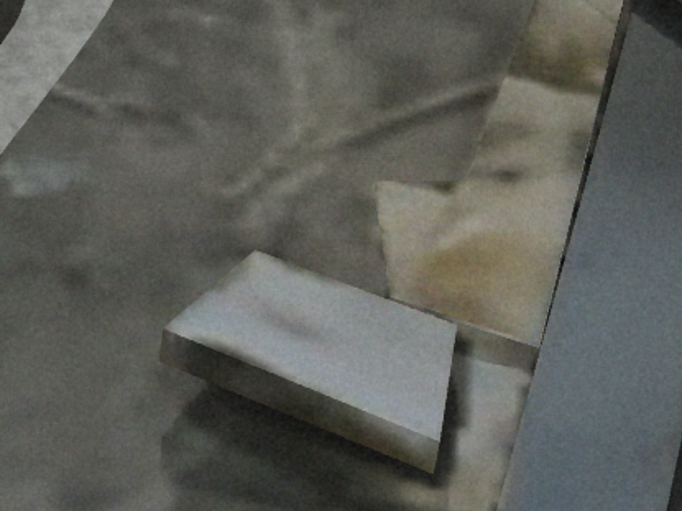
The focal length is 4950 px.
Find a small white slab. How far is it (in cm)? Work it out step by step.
Location: (370, 388)
Edges: (197, 300), (445, 399)
Span in pixels = sqrt((445 - 197)^2 + (399 - 300)^2) = 267 px
True span: about 3.8 cm
Distance = focal length * true span / span in pixels = 4950 * 3.8 / 267 = 70.4 cm
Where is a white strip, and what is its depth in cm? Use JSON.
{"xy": [30, 48], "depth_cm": 73.4}
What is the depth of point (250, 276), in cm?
69.0
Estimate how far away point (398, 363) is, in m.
0.682
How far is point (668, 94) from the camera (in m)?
0.726
